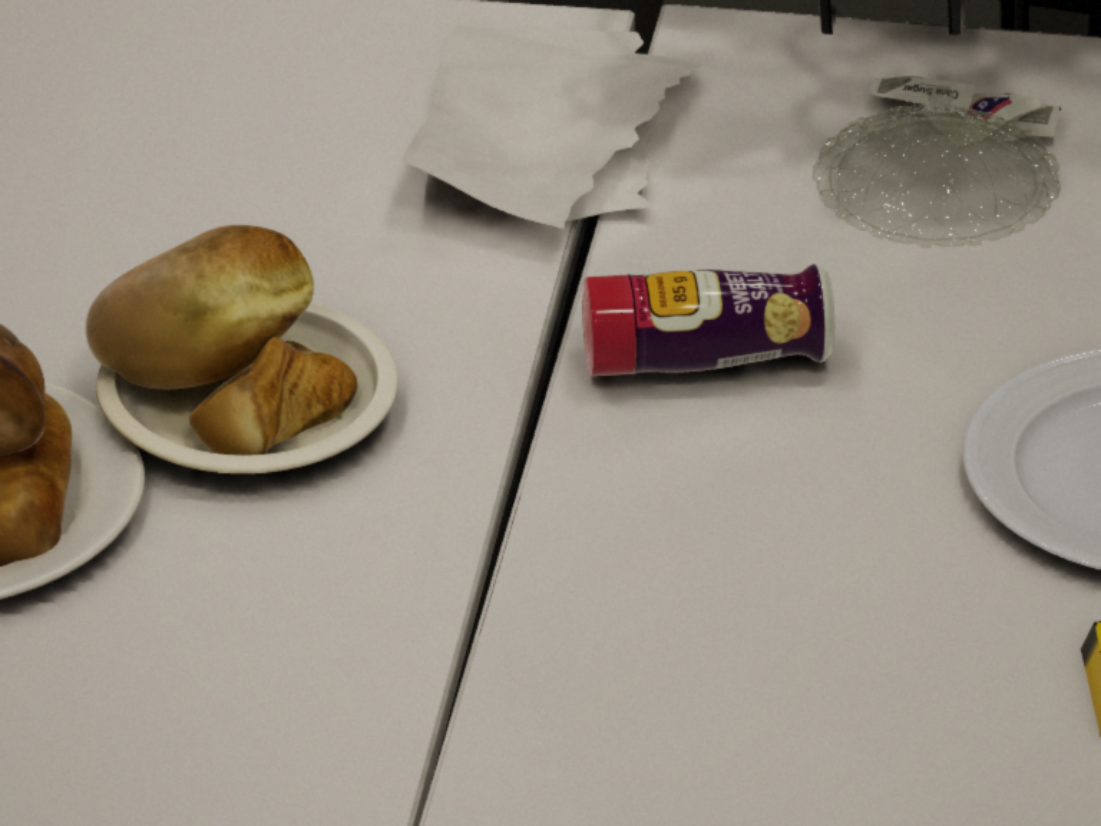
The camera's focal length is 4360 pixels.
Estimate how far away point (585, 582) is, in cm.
201.9
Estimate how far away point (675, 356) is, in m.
2.132
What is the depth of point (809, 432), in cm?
211.6
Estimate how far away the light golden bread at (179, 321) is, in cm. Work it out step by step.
True size ≈ 11.2 cm
Opposite edges: (99, 362), (305, 259)
Size in the image = √((305 − 99)² + (362 − 259)²) = 230 px
Depth = focal length × true size / size in the image = 4360 × 11.2 / 230 = 212.3 cm
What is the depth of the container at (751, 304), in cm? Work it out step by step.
True size ≈ 9.8 cm
Opposite edges: (635, 323), (834, 312)
Size in the image = √((834 − 635)² + (323 − 312)²) = 199 px
Depth = focal length × true size / size in the image = 4360 × 9.8 / 199 = 214.7 cm
